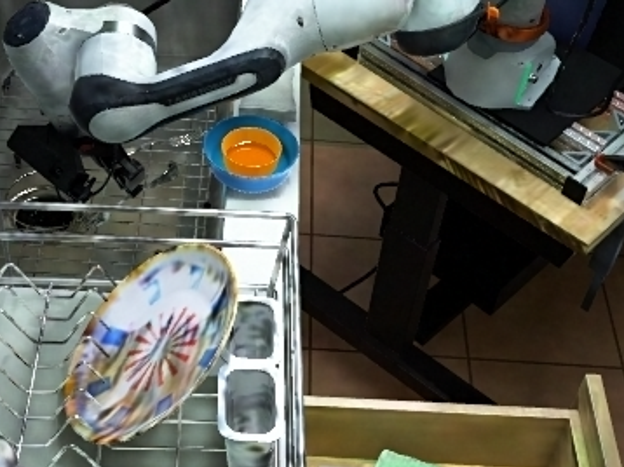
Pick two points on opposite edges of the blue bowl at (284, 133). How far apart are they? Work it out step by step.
Real size: about 11.4 cm
Edges: (206, 153), (297, 153)
Size in pixels = 297 - 206 = 91 px
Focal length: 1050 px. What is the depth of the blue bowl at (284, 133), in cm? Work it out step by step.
Depth = focal length * real size / size in pixels = 1050 * 11.4 / 91 = 131.5 cm
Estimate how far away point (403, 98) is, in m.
1.792
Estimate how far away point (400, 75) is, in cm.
178.8
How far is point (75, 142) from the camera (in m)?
1.383
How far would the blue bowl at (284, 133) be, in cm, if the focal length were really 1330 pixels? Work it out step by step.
Depth = focal length * real size / size in pixels = 1330 * 11.4 / 91 = 166.6 cm
